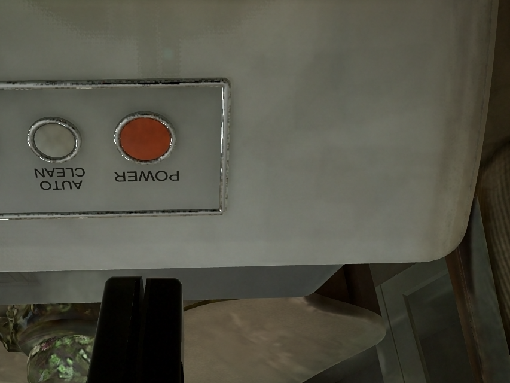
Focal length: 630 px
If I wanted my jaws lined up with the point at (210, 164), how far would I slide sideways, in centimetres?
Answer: right: 1.4 cm
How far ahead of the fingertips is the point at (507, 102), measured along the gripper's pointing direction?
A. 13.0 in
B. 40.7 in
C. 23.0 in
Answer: A
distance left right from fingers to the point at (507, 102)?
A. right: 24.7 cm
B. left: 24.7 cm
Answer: A
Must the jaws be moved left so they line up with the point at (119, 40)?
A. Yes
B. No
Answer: A
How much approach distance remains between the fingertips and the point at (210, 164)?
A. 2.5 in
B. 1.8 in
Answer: A
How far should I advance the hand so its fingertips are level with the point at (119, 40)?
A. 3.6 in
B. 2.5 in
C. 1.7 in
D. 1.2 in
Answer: B
